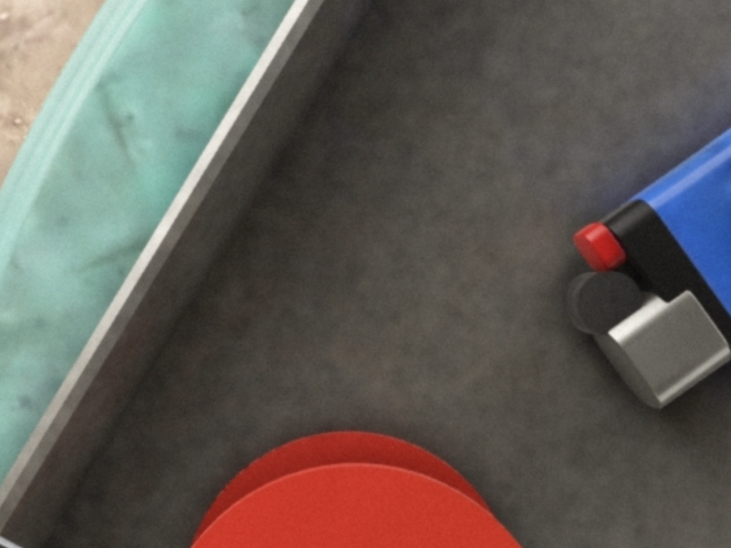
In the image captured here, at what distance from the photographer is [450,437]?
0.133 meters

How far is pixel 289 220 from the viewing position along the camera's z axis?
0.433 feet

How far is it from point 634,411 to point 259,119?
0.066 metres

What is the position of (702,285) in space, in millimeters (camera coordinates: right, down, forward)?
(43, 2, 123)

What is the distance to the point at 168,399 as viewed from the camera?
0.131 meters

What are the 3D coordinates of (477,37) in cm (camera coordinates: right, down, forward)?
(1.6, -3.3, 13.4)

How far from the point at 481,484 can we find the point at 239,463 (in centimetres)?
3.4

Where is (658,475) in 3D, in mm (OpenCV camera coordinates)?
(41, 28, 134)

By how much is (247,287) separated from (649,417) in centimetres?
5.9

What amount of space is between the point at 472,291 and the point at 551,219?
0.049 ft

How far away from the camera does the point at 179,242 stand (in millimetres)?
116

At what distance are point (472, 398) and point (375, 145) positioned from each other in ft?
0.124

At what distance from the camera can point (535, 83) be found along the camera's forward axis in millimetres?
134

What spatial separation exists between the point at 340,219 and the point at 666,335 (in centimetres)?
4.6

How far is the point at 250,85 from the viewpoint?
11.6 centimetres

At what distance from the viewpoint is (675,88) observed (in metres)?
0.135

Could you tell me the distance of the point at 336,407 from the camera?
132 millimetres

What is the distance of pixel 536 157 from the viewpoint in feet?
0.440
